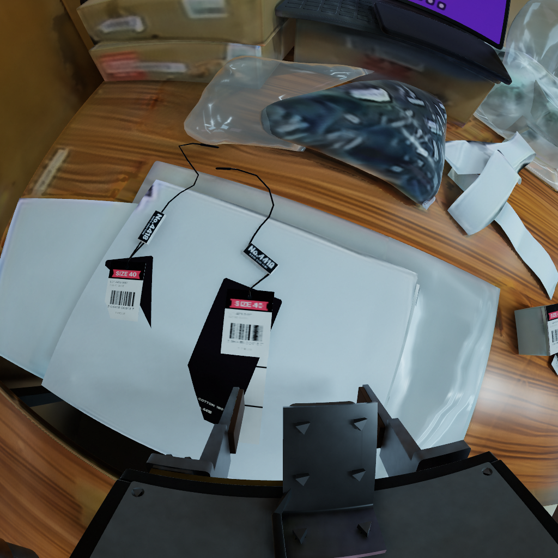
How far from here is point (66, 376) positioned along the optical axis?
0.640ft

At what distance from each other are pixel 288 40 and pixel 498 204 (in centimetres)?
35.0

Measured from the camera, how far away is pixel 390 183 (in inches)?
10.37

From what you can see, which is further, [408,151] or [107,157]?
[107,157]

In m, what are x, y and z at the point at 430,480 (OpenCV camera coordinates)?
(0.052, 0.069, 0.071)

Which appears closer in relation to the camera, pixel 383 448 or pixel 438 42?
pixel 383 448

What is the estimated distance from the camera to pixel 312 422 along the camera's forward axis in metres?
0.072

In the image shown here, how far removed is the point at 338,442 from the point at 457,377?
21.1cm

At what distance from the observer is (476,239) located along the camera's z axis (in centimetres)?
26.9

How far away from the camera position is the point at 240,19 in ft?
0.693

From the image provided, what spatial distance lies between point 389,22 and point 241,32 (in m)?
0.164

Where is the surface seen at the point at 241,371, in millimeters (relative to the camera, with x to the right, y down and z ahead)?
(-28, 69, 205)

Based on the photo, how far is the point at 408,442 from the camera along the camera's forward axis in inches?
4.13

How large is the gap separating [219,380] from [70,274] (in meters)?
0.191

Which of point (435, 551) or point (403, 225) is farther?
point (403, 225)

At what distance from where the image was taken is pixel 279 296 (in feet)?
0.722

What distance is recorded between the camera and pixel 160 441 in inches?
7.44
